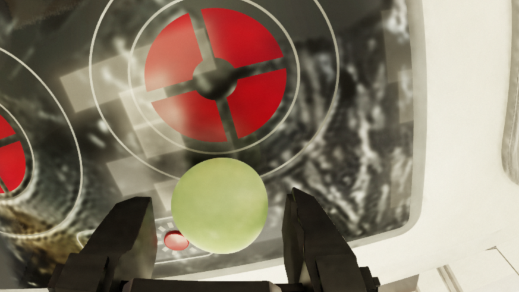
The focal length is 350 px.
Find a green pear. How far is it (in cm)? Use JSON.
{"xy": [220, 203], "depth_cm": 10.9}
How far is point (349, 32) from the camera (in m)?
0.110
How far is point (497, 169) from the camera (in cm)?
14.6
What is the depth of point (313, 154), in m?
0.136
